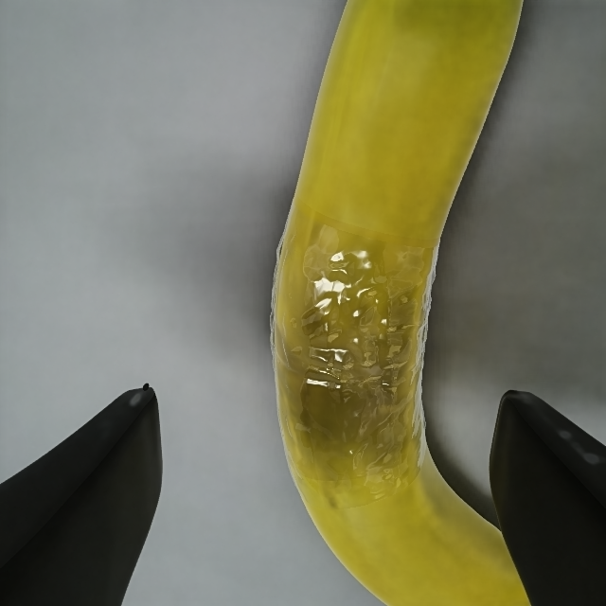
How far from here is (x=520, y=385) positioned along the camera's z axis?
0.161 meters

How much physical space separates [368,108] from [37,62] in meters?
0.101

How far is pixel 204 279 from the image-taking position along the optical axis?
0.174 m

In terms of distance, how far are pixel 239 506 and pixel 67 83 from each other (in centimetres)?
13.7

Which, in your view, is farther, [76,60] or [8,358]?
[8,358]

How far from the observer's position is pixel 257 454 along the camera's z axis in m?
0.193

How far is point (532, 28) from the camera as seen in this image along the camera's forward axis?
5.09 inches

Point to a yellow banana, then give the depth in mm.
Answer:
[419,141], 111 mm

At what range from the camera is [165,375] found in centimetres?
19.0

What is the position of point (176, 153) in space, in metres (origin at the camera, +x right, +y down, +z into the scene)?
(-0.033, -0.039, 0.161)

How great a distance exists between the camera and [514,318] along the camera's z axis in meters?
0.154

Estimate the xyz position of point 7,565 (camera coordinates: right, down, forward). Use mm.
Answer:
(-31, 28, 65)

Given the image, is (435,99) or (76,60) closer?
(435,99)

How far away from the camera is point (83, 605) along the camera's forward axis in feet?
0.280

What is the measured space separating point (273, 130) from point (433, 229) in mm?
52

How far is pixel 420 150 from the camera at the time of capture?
0.112m
